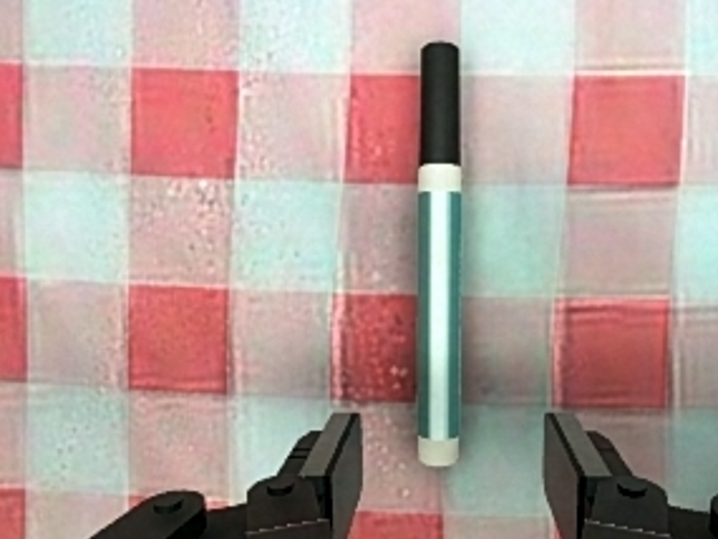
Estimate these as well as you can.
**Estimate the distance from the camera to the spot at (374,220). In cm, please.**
22.4 cm

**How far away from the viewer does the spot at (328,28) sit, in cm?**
22.6 cm

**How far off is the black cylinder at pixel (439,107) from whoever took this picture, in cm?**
20.5 cm

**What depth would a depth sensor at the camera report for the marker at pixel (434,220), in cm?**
20.5 cm

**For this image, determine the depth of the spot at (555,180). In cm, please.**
21.3 cm

